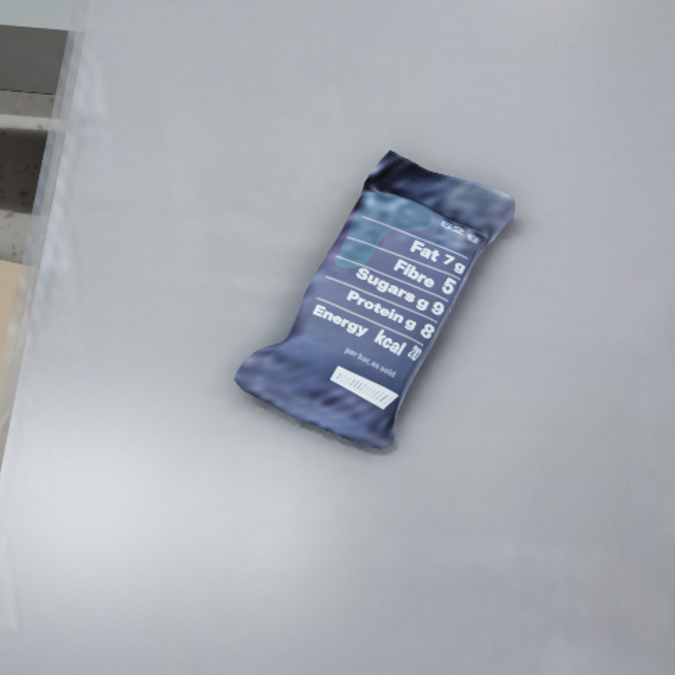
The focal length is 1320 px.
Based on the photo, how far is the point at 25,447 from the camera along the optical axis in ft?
1.803

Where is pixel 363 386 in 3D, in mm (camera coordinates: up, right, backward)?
(-20, 11, -543)

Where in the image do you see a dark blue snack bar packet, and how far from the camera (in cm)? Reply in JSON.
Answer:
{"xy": [361, 375], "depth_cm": 54.3}

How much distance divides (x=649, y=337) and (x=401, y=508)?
0.130 meters

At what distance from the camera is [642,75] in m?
0.606

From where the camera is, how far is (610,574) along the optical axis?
530 mm

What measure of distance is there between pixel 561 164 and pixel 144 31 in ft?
0.668

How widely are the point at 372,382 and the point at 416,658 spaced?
11.2cm

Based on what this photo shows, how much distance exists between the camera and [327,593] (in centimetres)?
52.8

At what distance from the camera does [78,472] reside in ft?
1.791

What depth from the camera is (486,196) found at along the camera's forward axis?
1.862 feet

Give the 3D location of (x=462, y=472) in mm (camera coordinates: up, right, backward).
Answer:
(-56, 52, -544)

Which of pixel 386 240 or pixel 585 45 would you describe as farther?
pixel 585 45

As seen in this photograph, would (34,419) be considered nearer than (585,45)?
Yes

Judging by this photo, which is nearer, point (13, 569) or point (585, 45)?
point (13, 569)

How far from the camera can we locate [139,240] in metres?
0.580

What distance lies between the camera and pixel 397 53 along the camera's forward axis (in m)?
0.611

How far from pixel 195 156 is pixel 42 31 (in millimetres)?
605
